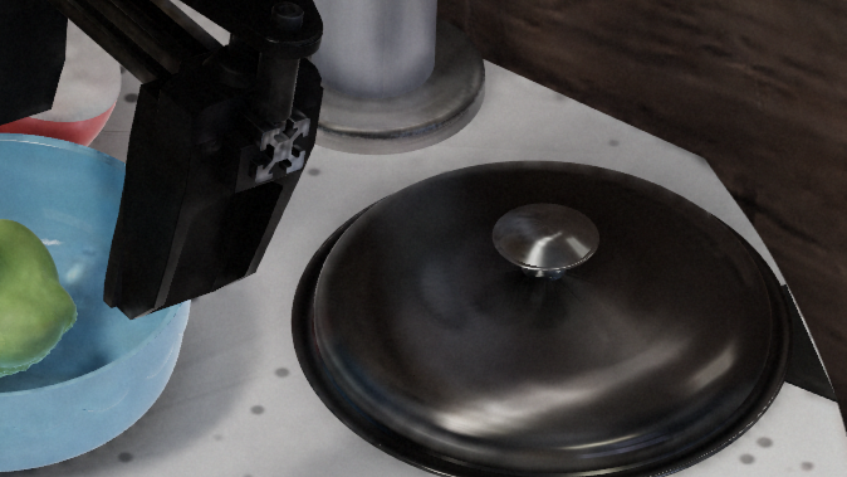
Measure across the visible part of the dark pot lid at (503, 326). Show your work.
True size ≈ 9.5 cm
Endpoints: (291, 326), (792, 326)
Size in pixels = 792 − 291 = 501 px
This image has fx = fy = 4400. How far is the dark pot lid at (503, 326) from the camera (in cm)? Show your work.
Depth = focal length × true size ÷ size in pixels = 4400 × 9.5 ÷ 501 = 83.4 cm
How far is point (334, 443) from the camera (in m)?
0.818
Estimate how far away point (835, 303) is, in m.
0.878
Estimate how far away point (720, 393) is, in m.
0.816
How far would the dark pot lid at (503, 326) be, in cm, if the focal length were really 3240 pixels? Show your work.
Depth = focal length × true size ÷ size in pixels = 3240 × 9.5 ÷ 501 = 61.4 cm
